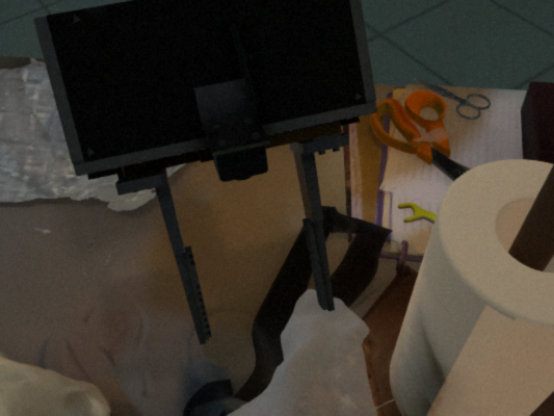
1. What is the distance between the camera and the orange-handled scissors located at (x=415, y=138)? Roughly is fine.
55 cm
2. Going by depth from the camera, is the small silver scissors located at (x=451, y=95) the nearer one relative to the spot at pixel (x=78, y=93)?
no
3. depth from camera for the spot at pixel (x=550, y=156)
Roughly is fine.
49 cm
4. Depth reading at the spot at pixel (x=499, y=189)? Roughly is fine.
27 cm
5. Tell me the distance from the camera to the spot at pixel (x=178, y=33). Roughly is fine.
27 cm
